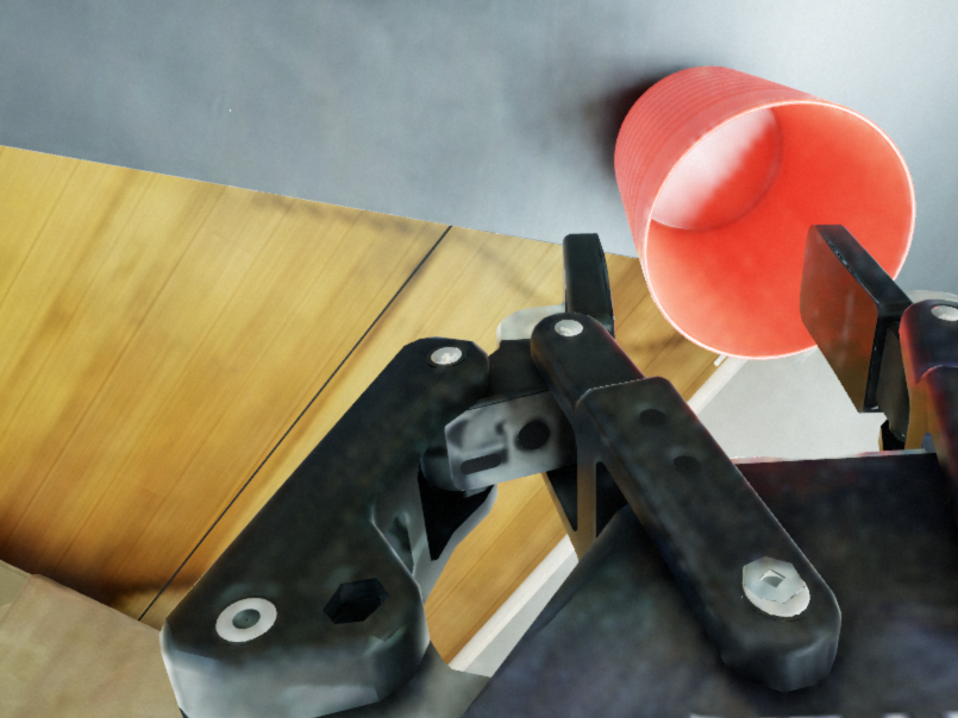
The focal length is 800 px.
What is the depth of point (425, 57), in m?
0.270
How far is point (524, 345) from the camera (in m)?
0.128
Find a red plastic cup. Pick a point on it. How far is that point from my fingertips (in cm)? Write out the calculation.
Where the fingertips would meet: at (699, 270), depth: about 16.9 cm
Red plastic cup: at (734, 234), depth: about 29.5 cm
Ahead = object depth - fingertip depth = 29.5 - 16.9 = 12.6 cm
Right of the fingertips: about 3.5 cm
Down from the fingertips: about -1.3 cm
Straight-line distance = sqrt(ahead^2 + right^2 + down^2) = sqrt(12.6^2 + 3.5^2 + (-1.3)^2) = 13.1 cm
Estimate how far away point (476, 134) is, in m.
0.282
